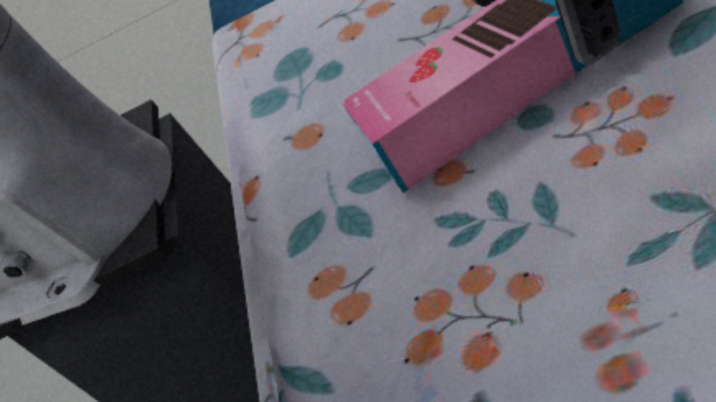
Measure how far the spot at (347,102) and the spot at (497,117) are from each other.
A) 9.1 cm
B) 18.2 cm
C) 2.3 cm
D) 4.5 cm
A
Find the distance between the spot at (65,295) and the camera.
A) 63.3 cm
B) 31.8 cm
A
What's the distance to the spot at (42,228) from the camera position?
A) 126.8 cm
B) 88.4 cm
C) 61.6 cm
D) 42.9 cm
C
Not the pixel distance, the real one: how far is the spot at (469,35) from the spot at (78,188)?
A) 76.0 cm
B) 26.8 cm
C) 37.9 cm
D) 53.7 cm
B
Distance of the spot at (111,241) from the lens?
A) 92.8 cm
B) 64.5 cm
B
